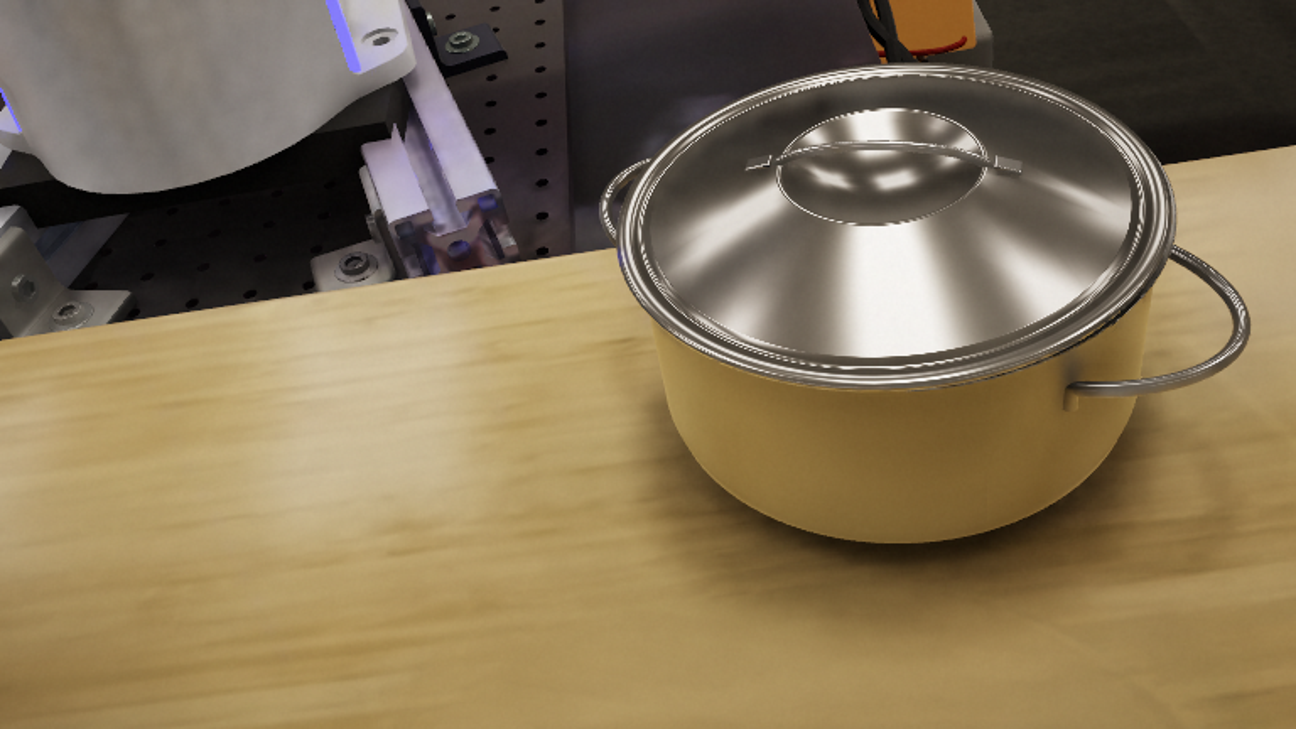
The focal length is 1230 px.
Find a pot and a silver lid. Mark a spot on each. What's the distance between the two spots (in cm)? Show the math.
Pot: pixel (898, 475), depth ≈ 25.3 cm
Silver lid: pixel (989, 274), depth ≈ 24.4 cm
Offset across the image ≈ 4.4 cm
Depth offset = 25.3 − 24.4 = 0.9 cm
Distance = √(offset across the image² + depth offset²) = √(4.4² + 0.9²) = 4.5 cm
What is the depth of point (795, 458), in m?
0.259
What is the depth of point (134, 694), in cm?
27.9
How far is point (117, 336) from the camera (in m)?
0.383
